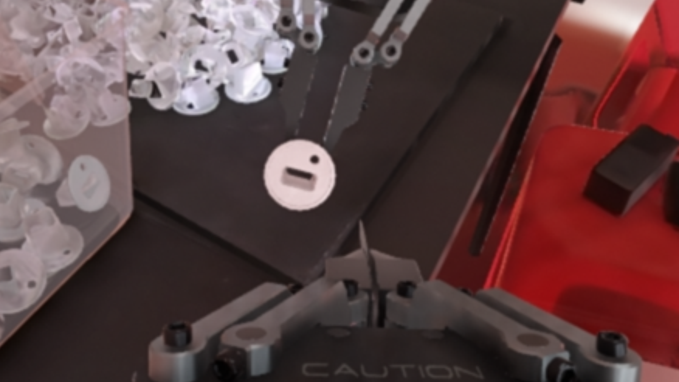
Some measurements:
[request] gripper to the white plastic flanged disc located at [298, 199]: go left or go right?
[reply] I'd say left.
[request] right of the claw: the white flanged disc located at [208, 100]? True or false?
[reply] false
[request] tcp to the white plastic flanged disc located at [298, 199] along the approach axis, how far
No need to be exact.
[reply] About 8 centimeters.
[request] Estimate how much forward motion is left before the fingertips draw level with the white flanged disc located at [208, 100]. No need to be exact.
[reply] Around 24 centimeters forward.
